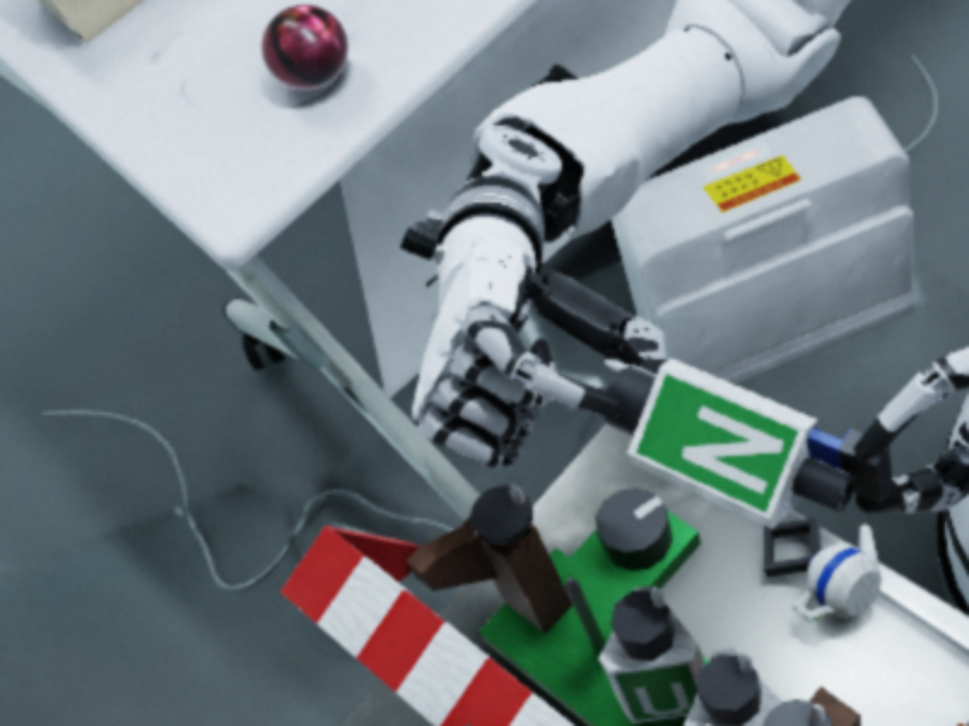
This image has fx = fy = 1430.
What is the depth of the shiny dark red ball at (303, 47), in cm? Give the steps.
Physical size ~ 7.1 cm
Endpoints: (260, 47), (348, 47)
Size in the image = 348 - 260 = 88 px
Depth = focal length * physical size / size in the image = 1430 * 7.1 / 88 = 115.4 cm
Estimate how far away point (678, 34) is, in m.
0.95
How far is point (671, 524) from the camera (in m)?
0.86
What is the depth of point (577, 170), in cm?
89.0
